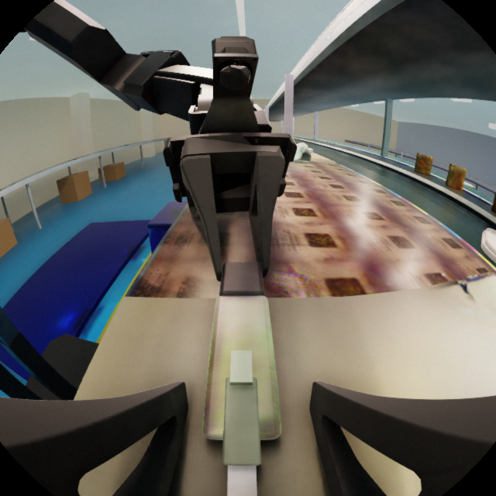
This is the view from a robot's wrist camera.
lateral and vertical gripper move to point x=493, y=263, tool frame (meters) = right 0.35 / up 0.04
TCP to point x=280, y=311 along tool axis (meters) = 0.04
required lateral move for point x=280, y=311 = right
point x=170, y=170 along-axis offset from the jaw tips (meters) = 0.09
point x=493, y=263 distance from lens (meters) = 0.17
